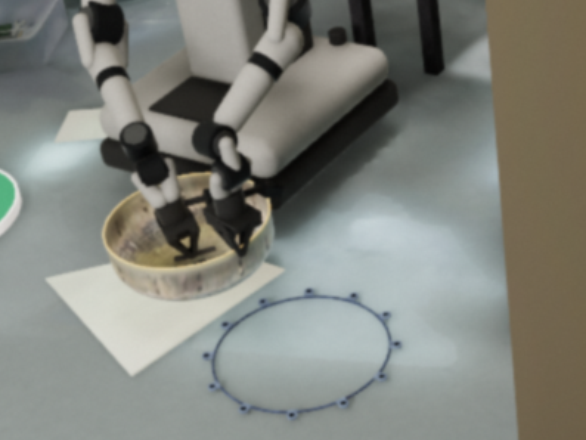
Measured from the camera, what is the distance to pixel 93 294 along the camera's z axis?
281.9cm

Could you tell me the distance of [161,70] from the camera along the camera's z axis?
10.300ft

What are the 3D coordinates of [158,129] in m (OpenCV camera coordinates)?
(-0.279, -0.188, 2.956)

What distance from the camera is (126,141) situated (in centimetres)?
268.1

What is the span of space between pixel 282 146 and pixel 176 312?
0.400m

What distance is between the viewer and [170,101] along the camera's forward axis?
2998mm

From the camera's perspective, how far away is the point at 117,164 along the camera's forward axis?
10.116 feet

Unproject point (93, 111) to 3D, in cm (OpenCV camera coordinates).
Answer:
(-48.3, -26.3, 345.9)

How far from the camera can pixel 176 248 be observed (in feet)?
9.030

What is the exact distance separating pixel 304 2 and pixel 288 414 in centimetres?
72.9

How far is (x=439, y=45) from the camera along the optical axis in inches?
131.40

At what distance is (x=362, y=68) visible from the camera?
9.944ft
